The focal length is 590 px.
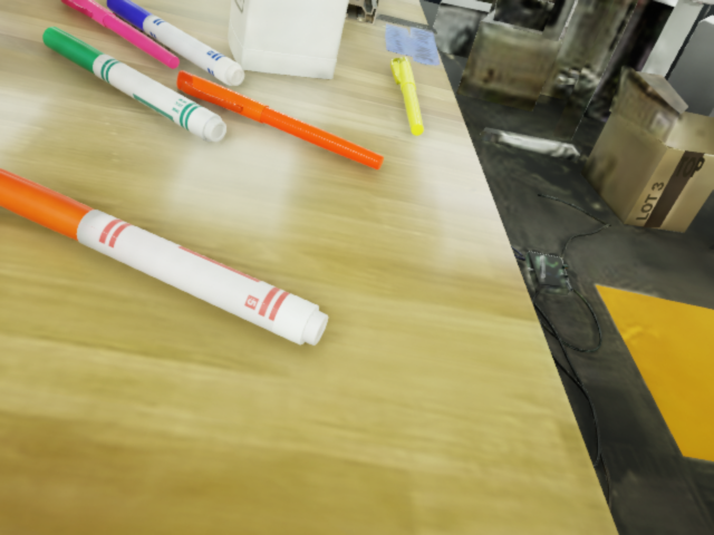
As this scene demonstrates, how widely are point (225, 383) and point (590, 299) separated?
169.7 cm

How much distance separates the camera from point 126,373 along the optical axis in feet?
0.59

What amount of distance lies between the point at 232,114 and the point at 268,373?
202 mm

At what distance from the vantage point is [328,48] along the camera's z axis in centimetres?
41.7

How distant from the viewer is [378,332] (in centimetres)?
22.3

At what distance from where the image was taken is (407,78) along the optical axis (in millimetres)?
443

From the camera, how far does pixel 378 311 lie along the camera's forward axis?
0.763ft

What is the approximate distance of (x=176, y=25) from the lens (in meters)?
0.45

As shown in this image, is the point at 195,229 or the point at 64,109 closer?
the point at 195,229

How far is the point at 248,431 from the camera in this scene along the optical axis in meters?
0.17

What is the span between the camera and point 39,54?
0.35 meters

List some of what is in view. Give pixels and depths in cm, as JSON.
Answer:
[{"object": "orange marker", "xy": [304, 127], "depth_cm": 33.3}, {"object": "yellow marker", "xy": [409, 99], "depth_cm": 41.1}]

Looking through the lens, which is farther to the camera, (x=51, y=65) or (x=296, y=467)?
(x=51, y=65)

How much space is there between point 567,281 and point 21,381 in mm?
1667

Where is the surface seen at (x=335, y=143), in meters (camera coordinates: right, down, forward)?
(-0.012, -0.069, 0.329)

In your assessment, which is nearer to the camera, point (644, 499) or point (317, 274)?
point (317, 274)

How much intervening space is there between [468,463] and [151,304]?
118mm

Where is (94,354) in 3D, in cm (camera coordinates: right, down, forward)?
(-8.1, 2.7, 18.3)
